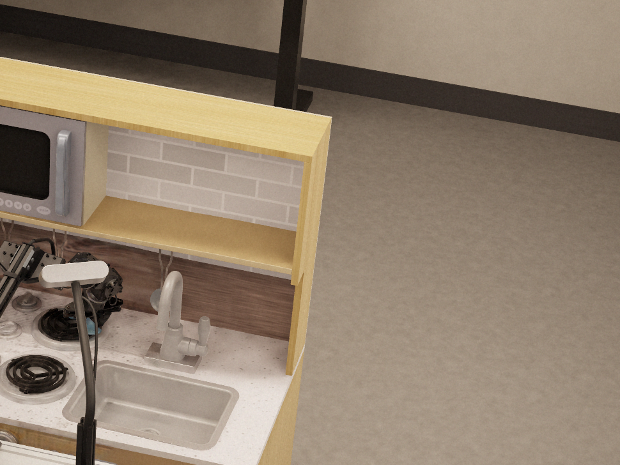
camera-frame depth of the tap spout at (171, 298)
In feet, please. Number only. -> 8.3
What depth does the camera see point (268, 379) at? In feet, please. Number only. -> 8.4
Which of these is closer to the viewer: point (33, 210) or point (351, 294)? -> point (33, 210)
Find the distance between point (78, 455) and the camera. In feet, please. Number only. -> 6.2
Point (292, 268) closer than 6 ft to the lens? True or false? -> false
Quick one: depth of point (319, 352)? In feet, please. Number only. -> 12.4
